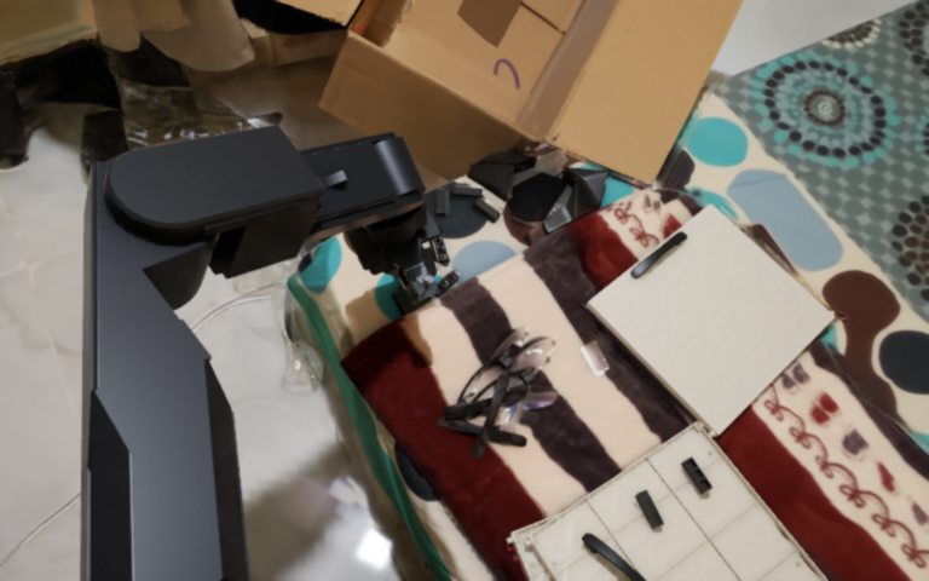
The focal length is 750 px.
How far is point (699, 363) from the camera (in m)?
1.02
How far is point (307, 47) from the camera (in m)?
1.48
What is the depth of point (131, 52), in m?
1.49
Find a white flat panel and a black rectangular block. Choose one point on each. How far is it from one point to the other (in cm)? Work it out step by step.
White flat panel: at (708, 309), depth ≈ 105.9 cm
Black rectangular block: at (645, 502), depth ≈ 91.1 cm
Offset across the image ≈ 26.2 cm
Depth offset = 105.9 − 91.1 = 14.8 cm
Straight-line distance = √(offset across the image² + depth offset²) = √(26.2² + 14.8²) = 30.1 cm
